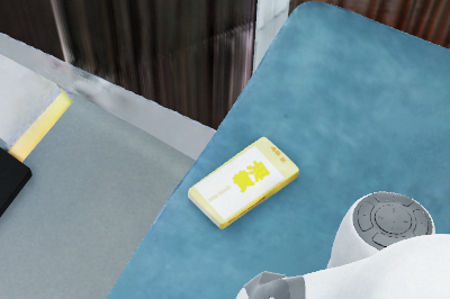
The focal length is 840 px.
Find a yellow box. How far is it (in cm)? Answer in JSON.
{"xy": [259, 181], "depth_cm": 120.9}
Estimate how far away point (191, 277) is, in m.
1.16
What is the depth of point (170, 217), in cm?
120.7
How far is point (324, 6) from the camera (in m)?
1.41
